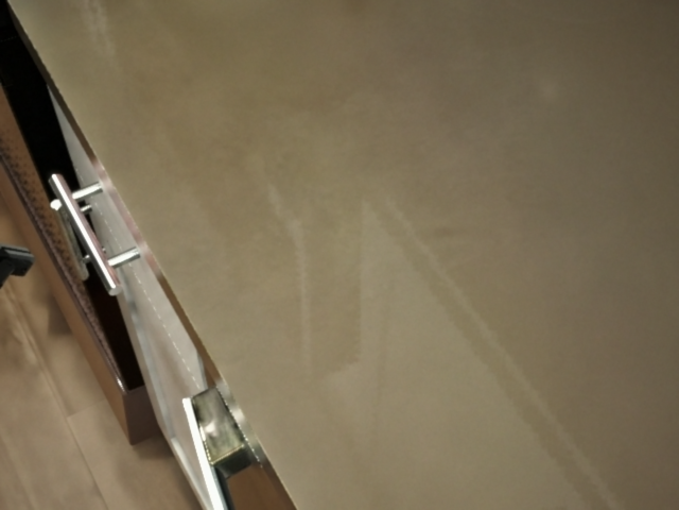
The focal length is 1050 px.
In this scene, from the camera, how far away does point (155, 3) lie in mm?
818

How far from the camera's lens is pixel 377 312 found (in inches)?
26.18

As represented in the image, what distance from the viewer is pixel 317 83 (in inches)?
30.41

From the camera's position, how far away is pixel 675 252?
2.266 feet

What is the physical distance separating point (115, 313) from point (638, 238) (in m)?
0.727

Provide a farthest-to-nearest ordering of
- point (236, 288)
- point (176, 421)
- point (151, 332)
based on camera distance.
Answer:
1. point (176, 421)
2. point (151, 332)
3. point (236, 288)

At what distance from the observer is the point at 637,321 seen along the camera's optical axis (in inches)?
26.05

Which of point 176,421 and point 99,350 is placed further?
point 99,350

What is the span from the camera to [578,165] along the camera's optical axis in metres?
0.731

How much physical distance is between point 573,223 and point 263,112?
0.763 feet

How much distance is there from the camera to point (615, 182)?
72.3 cm

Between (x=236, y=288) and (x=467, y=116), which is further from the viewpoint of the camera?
(x=467, y=116)

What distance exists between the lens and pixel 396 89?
2.524ft

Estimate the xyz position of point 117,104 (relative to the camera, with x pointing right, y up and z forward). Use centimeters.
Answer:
(-16.1, 10.9, 76.1)

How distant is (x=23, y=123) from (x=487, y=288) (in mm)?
490

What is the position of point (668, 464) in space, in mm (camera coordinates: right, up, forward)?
(191, -121, 609)

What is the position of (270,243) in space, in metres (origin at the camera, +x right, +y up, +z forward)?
(-0.046, 0.007, 0.694)

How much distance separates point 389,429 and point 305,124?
24.1cm

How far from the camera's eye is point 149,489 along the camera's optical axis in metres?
1.556

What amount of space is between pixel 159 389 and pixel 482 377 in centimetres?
72.8

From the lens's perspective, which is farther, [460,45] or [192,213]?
[460,45]

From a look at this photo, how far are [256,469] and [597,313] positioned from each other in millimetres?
261

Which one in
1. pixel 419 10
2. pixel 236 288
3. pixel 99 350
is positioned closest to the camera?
pixel 236 288
